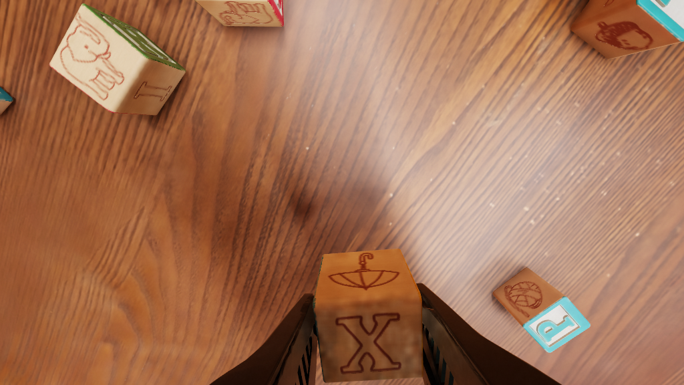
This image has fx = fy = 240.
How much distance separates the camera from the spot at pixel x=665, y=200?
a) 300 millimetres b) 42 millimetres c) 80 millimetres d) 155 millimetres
d
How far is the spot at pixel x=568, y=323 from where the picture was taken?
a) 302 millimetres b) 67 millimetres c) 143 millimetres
c
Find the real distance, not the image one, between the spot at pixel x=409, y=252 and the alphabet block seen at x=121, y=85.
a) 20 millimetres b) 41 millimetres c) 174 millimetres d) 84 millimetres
c
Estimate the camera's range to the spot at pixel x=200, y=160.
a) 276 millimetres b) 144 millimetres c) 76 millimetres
b
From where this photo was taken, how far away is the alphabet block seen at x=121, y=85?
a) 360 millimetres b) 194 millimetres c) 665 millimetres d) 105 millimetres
d
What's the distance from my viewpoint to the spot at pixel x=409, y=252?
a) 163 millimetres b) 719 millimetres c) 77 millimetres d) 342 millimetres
a
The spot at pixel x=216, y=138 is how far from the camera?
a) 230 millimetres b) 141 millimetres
b
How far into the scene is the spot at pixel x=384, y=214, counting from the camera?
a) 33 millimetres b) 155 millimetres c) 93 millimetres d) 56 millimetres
b
